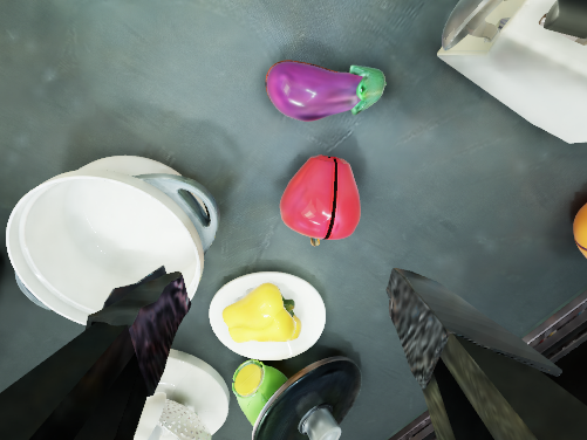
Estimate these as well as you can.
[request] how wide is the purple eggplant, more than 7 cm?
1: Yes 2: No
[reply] 2
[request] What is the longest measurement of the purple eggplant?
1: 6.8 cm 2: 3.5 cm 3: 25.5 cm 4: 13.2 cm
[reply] 1
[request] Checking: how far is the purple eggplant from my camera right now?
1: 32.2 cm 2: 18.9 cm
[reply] 2
